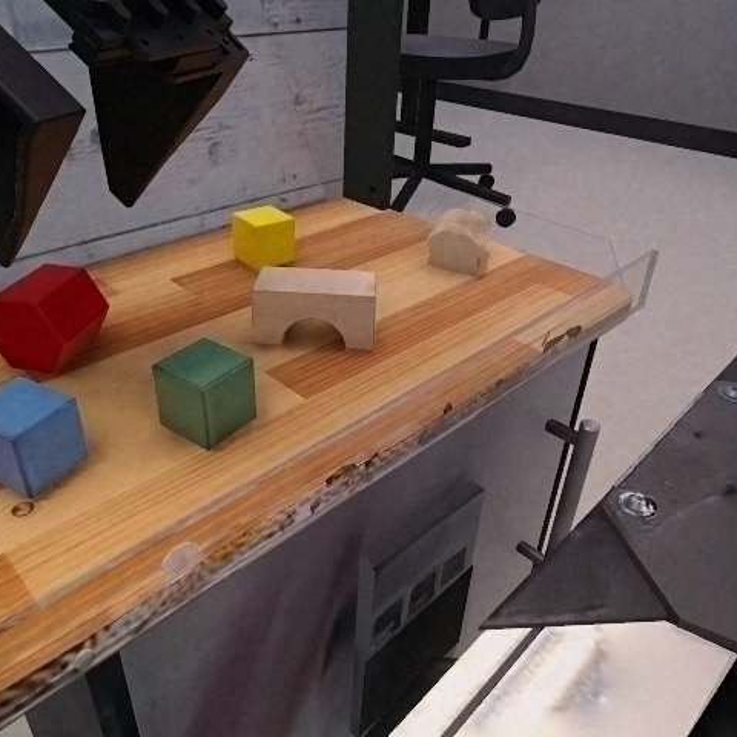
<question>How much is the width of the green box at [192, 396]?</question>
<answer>About 4.0 centimetres</answer>
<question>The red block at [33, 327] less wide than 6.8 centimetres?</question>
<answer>Yes</answer>
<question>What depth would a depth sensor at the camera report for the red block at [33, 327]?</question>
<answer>About 29.3 centimetres</answer>
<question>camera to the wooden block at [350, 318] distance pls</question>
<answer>About 32.2 centimetres</answer>
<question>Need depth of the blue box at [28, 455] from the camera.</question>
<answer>About 22.9 centimetres</answer>
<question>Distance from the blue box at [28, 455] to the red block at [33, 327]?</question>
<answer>About 8.5 centimetres</answer>
